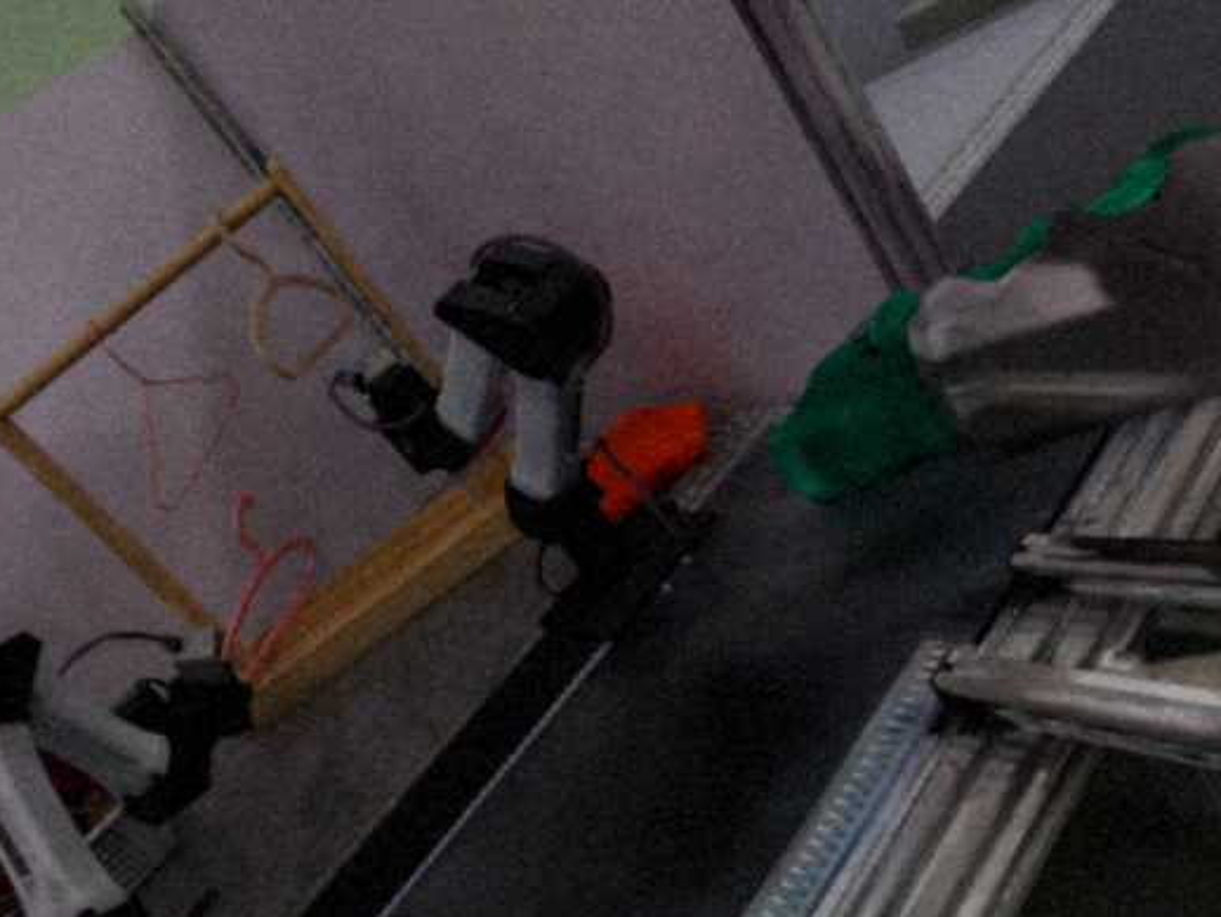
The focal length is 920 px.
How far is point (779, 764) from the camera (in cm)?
65.8
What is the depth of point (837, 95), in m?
0.821
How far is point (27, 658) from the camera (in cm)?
89.2
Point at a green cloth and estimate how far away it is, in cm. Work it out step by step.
Position in the image: (873, 397)
Edges: (768, 439), (921, 375)
Size in the image = √((921 - 768)² + (439 - 375)²) = 166 px
Physical size ≈ 13.9 cm
Distance from the camera = focal length × physical size / size in the image = 920 × 13.9 / 166 = 77.0 cm
